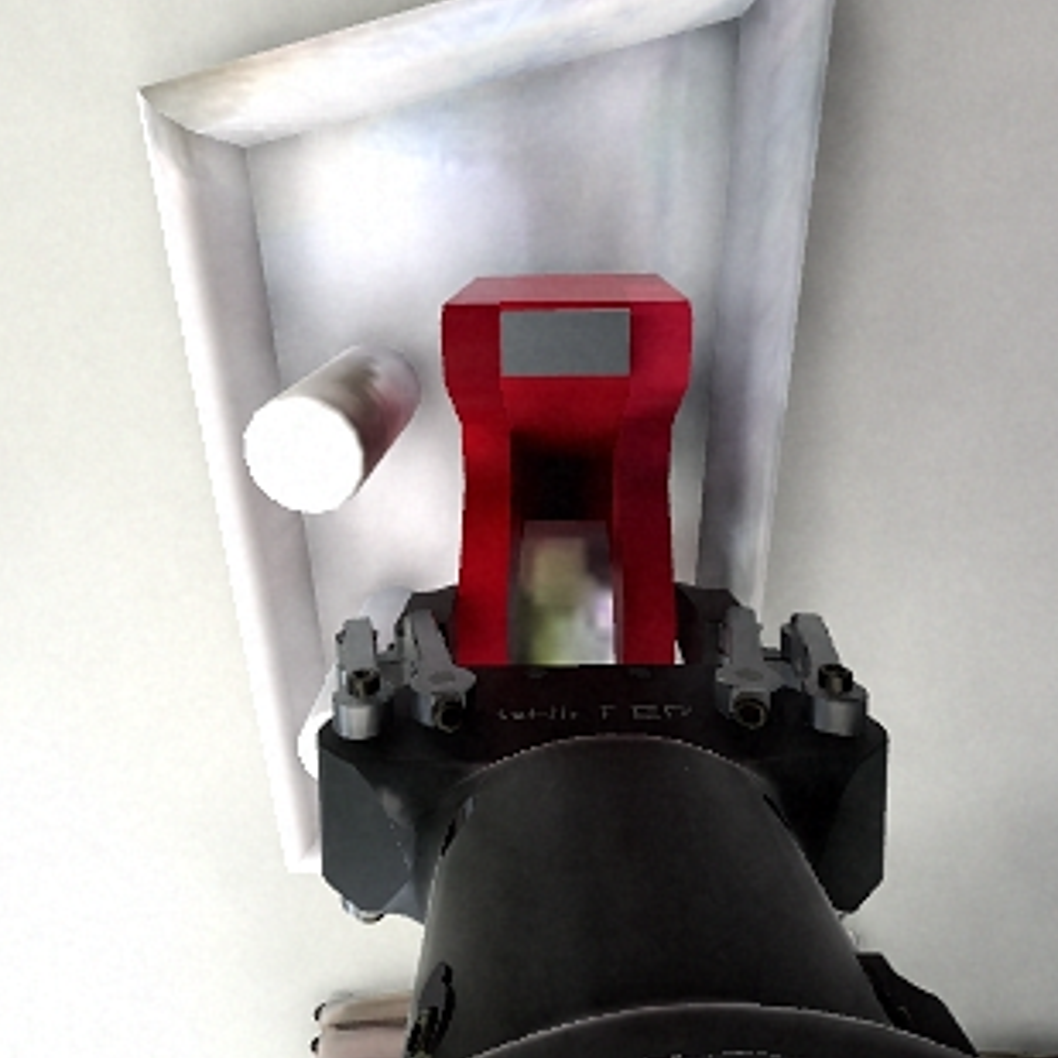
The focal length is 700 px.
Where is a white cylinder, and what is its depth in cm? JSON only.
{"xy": [371, 388], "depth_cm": 21.8}
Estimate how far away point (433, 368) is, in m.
0.265
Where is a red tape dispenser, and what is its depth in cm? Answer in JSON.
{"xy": [587, 539], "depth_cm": 19.4}
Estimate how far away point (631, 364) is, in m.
0.169
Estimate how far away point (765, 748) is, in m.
0.108
